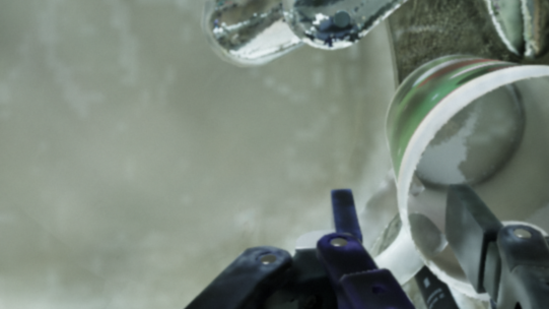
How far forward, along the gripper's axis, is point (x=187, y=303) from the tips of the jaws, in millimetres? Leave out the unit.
179
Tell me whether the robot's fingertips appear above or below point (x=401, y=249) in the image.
above
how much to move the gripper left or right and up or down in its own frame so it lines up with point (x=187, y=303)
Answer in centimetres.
left by 13.4 and down by 16.4
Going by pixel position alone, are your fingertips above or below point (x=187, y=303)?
above
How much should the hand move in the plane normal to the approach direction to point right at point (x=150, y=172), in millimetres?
left by 168 and down by 71
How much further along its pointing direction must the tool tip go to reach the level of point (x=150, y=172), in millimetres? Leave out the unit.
238
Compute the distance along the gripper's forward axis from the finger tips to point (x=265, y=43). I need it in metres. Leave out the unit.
0.034
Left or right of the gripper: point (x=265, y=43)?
left
